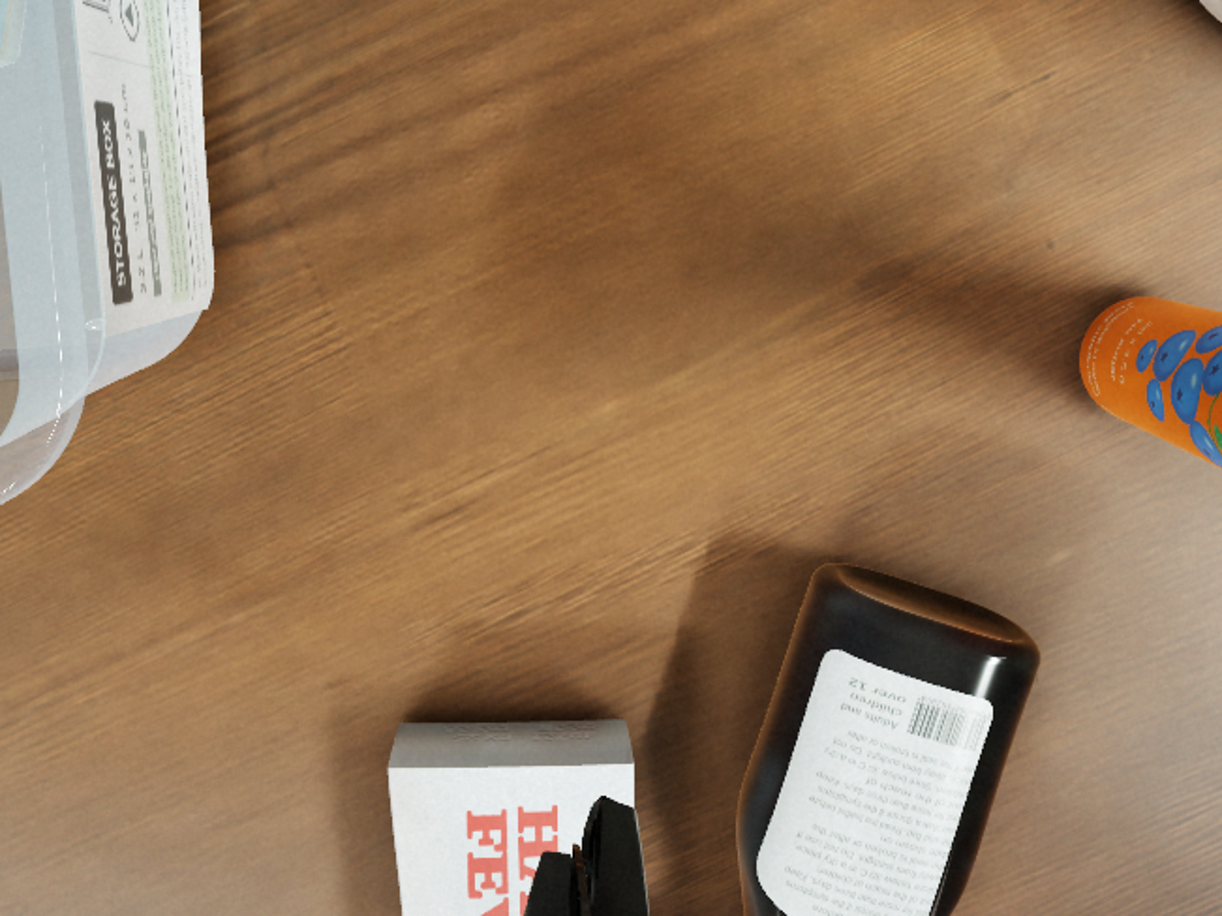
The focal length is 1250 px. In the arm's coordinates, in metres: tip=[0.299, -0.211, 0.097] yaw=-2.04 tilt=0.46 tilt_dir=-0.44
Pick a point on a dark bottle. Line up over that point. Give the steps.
Dark bottle: at (875, 845)
Spot straight below the gripper: (622, 470)
Error right in the image ≈ 0.051 m
Error up in the image ≈ -0.067 m
Image right, in the arm's axes = (cos(yaw), sin(yaw)) = (cos(-2.04), sin(-2.04)) = (-0.452, -0.892)
Image up, in the arm's axes = (-sin(yaw), cos(yaw)) = (0.892, -0.452)
Move = error right * image right + error up * image up = 0.051 * (-0.452, -0.892) + (-0.067) * (0.892, -0.452) = (-0.083, -0.015) m
Target = tip + move = (0.299, -0.211) + (-0.083, -0.015) = (0.216, -0.226) m
Length of the move = sqrt((-0.083)^2 + (-0.015)^2) = 0.084 m
Already lined up (within 0.02 m)? 0.084 >= 0.02, so no
